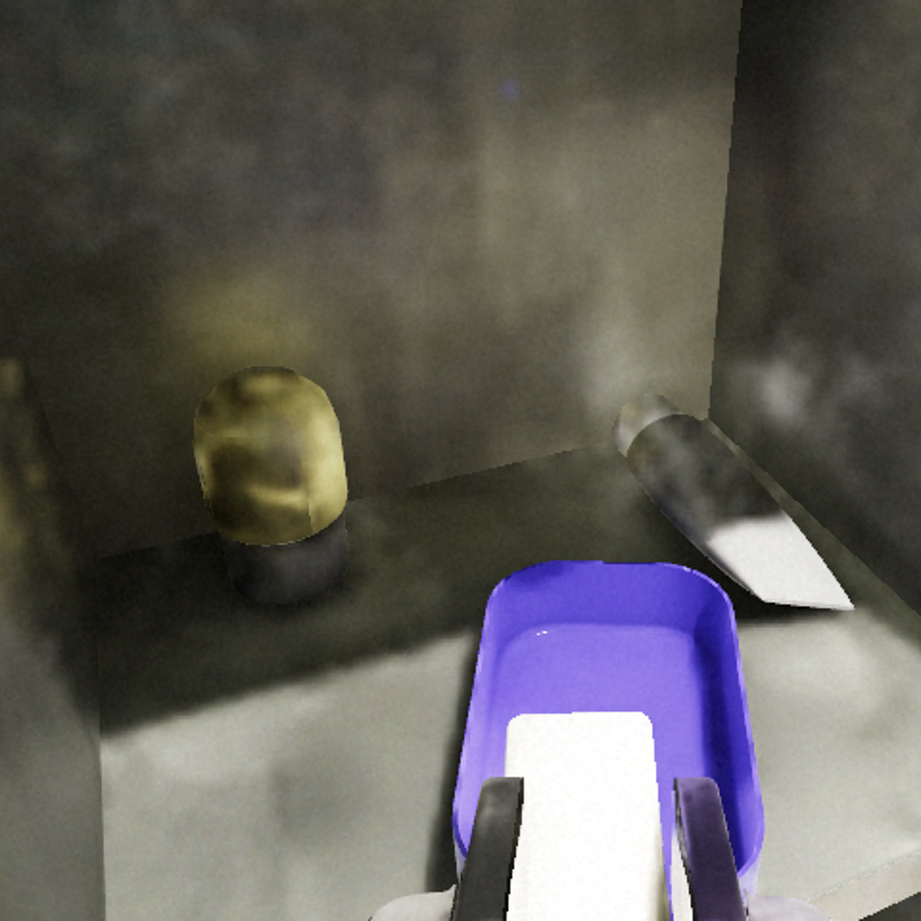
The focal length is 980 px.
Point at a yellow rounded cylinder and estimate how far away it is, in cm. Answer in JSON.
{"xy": [242, 461], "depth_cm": 27.6}
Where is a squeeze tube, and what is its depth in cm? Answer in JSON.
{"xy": [779, 563], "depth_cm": 30.2}
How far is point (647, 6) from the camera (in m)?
0.31
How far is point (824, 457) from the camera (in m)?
0.34
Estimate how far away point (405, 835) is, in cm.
23.9
